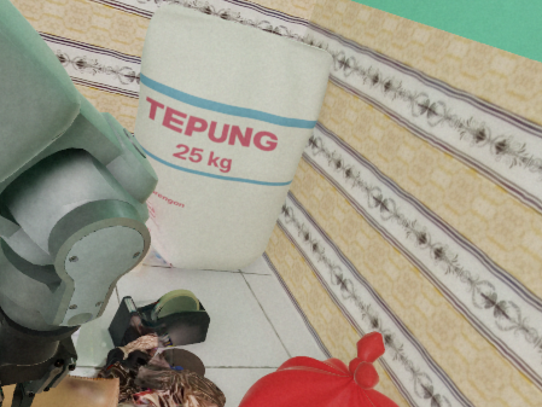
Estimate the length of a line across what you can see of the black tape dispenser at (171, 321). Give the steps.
Physical size ≈ 16.8 cm
Edges: (112, 320), (208, 323)
Apparent size = √((208 - 112)² + (323 - 320)²) = 96 px
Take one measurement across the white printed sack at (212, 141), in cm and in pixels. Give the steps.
Physical size ≈ 50.4 cm
Edges: (175, 266), (247, 25)
Apparent size = √((247 - 175)² + (266 - 25)²) = 252 px
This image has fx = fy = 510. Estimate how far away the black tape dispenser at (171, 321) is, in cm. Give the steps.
Depth = focal length × physical size / apparent size = 510 × 16.8 / 96 = 89.2 cm
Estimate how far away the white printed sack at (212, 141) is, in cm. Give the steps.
Depth = focal length × physical size / apparent size = 510 × 50.4 / 252 = 102.0 cm
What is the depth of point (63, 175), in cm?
28.1
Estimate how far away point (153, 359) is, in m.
0.834
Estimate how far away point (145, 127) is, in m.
1.008
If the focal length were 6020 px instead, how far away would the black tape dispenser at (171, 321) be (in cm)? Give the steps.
Depth = focal length × physical size / apparent size = 6020 × 16.8 / 96 = 1053.5 cm
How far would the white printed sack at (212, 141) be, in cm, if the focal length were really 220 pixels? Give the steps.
Depth = focal length × physical size / apparent size = 220 × 50.4 / 252 = 44.0 cm
